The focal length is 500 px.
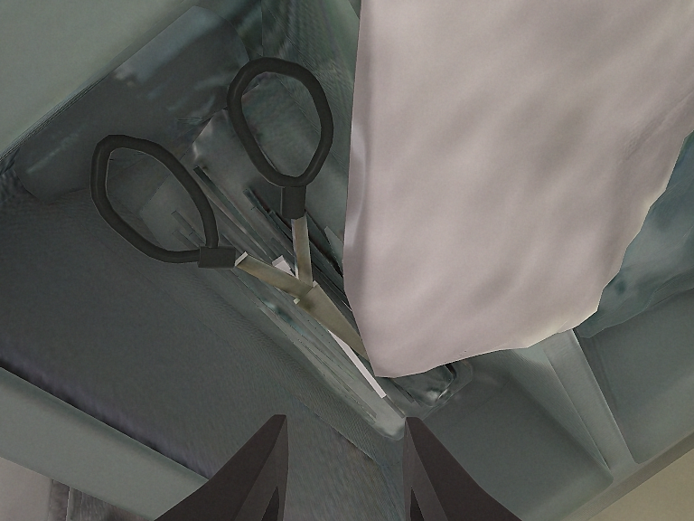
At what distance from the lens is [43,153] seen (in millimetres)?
149

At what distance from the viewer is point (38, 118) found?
8.7cm

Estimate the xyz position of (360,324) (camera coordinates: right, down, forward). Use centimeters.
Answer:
(0.3, 1.6, 12.9)

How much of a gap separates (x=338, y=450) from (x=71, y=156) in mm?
176

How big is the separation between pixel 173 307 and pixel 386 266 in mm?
104

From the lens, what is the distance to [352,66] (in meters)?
0.120

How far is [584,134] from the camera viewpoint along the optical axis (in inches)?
5.03

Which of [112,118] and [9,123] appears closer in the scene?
[9,123]

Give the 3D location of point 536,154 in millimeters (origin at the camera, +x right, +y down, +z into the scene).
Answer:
(47, -26, 124)

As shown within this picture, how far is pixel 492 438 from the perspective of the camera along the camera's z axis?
0.275 m

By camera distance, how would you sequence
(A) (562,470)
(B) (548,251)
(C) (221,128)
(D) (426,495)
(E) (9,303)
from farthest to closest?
1. (A) (562,470)
2. (C) (221,128)
3. (B) (548,251)
4. (E) (9,303)
5. (D) (426,495)

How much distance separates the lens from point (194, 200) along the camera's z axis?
17.1 cm

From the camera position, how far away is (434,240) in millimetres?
121

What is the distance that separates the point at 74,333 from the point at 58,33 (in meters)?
0.081

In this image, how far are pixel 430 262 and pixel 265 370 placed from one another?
0.127 meters

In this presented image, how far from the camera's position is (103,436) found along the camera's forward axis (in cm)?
12.6

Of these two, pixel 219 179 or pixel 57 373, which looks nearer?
pixel 57 373
